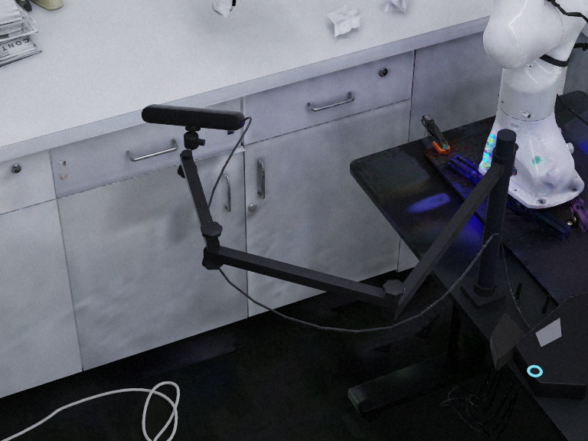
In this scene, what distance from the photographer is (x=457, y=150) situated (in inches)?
113.53

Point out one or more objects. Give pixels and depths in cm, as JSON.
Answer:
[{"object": "newspaper", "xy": [21, 52], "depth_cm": 293.5}]

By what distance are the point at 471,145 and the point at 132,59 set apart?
0.746 metres

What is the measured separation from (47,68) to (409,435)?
120.9 centimetres

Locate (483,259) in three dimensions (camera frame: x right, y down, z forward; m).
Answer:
(0.346, 0.071, 2.509)

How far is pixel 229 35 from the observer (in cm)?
300.4

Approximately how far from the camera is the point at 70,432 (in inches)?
128.82

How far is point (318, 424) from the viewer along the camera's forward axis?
3293 mm

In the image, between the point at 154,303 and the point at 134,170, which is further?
the point at 154,303

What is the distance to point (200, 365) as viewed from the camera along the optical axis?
342.7cm

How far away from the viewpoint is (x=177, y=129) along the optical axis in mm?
2926

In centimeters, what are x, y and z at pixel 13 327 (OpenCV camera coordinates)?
(-63.2, 24.1, 309.3)

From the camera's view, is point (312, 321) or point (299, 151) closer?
point (299, 151)

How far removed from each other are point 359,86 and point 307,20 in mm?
187

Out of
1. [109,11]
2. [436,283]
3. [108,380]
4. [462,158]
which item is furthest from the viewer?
[436,283]

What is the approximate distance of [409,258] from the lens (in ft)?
11.610

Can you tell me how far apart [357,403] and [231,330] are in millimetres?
449

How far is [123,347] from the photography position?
10.793 feet
